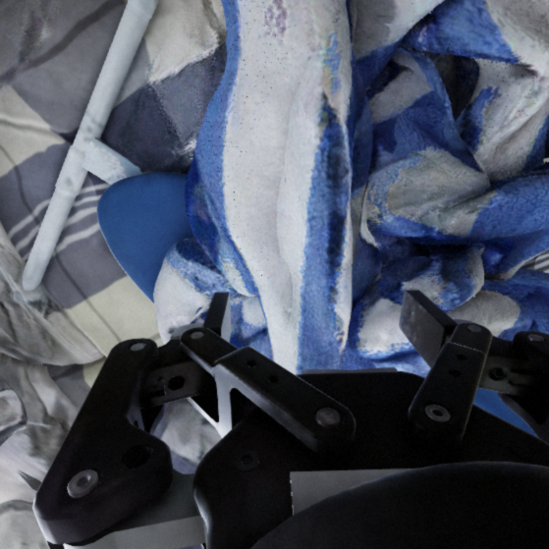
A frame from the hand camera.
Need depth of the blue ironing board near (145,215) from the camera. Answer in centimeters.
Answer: 33.2
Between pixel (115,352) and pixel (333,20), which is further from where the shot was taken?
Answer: pixel (333,20)
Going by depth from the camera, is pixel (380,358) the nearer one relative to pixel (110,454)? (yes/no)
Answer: No
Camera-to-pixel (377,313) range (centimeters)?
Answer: 23.7
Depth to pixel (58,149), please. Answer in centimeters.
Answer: 34.3
